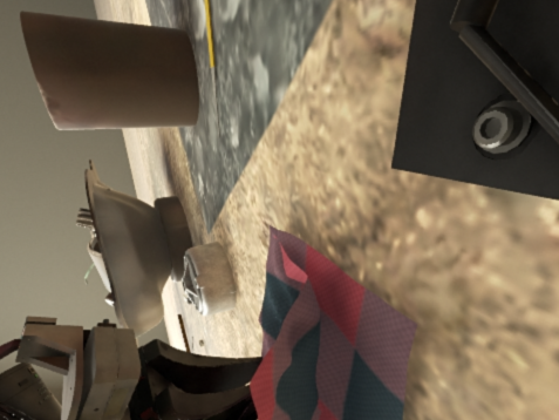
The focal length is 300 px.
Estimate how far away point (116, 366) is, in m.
0.162
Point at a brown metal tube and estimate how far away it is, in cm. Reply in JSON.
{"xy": [95, 73], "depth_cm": 30.4}
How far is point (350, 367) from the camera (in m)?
0.191
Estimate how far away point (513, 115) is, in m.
0.073
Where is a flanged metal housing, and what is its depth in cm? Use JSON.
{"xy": [142, 253], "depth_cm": 55.7}
